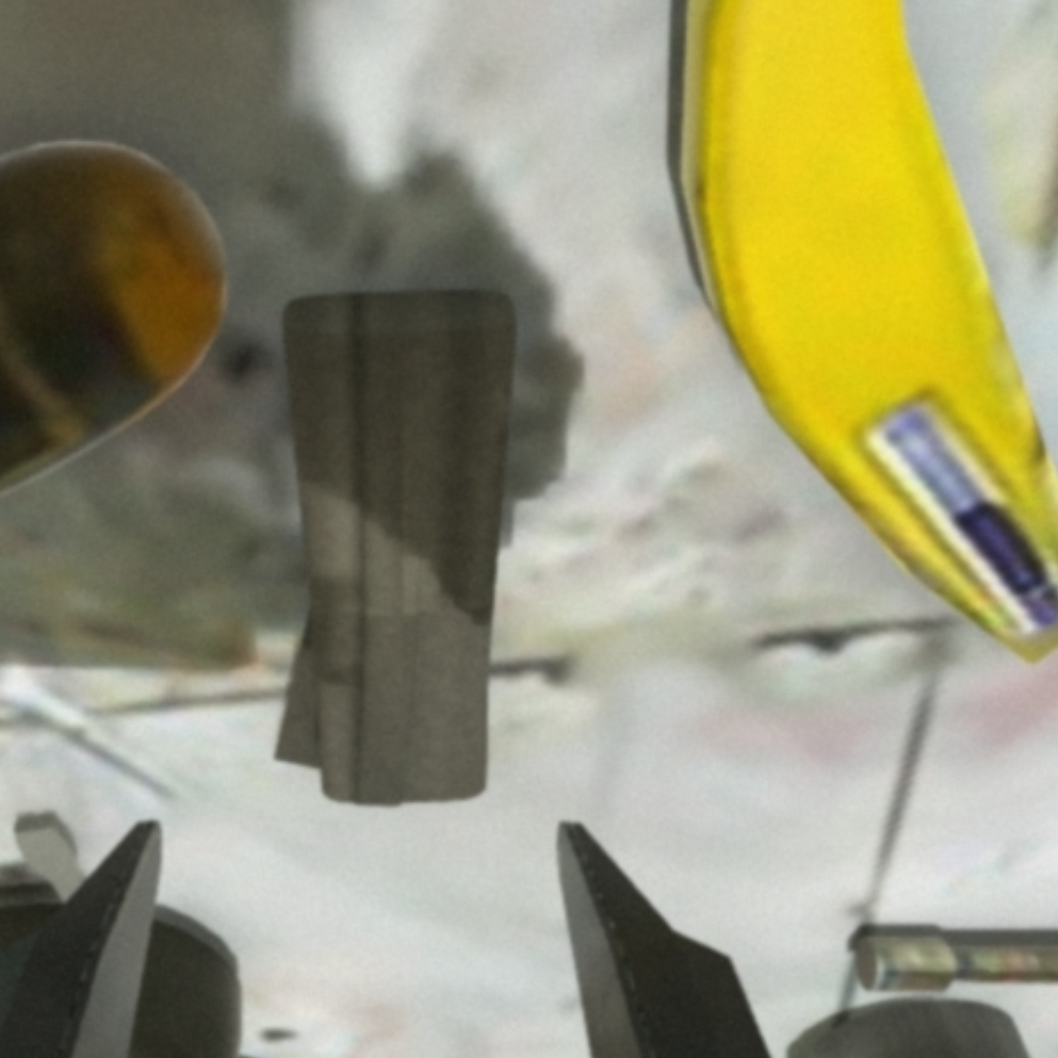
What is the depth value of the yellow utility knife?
14.3 cm

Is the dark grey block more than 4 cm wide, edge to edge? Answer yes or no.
no

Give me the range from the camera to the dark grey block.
16.8 cm

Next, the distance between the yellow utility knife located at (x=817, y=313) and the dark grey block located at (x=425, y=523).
5.9 cm

